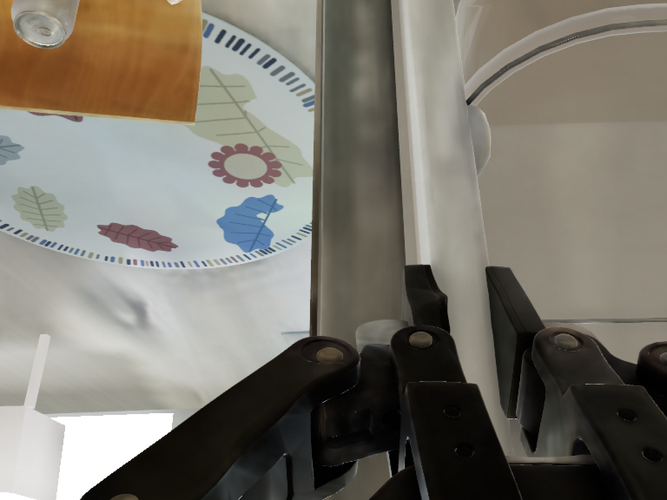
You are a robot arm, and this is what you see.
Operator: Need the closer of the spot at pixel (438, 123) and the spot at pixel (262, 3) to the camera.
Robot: spot at pixel (438, 123)
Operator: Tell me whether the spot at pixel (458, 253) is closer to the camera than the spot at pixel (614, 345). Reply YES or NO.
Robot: YES
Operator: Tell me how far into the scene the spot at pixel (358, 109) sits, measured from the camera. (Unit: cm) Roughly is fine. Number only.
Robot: 24
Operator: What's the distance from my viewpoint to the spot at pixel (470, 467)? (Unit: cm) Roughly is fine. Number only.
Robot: 9
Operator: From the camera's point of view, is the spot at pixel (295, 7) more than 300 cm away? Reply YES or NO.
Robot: NO
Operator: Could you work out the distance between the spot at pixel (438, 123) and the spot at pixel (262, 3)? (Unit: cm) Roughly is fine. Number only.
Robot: 151
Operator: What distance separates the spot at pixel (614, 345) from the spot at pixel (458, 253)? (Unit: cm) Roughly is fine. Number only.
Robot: 11
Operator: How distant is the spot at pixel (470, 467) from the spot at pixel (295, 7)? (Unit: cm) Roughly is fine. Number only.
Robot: 162
